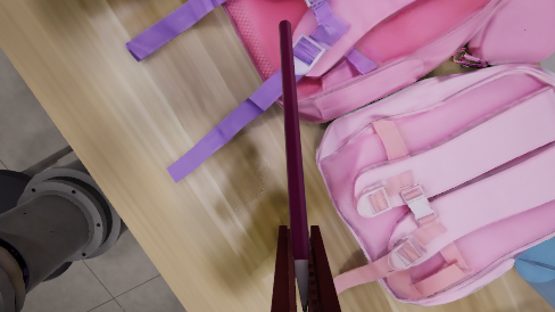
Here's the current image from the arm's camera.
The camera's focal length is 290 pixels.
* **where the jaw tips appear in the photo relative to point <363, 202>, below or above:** below
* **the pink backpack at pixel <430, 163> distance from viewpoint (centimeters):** 35
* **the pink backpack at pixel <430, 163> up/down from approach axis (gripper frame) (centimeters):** 6 down
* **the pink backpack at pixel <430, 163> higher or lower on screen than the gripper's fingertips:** higher
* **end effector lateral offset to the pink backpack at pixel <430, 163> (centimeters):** 17 to the right
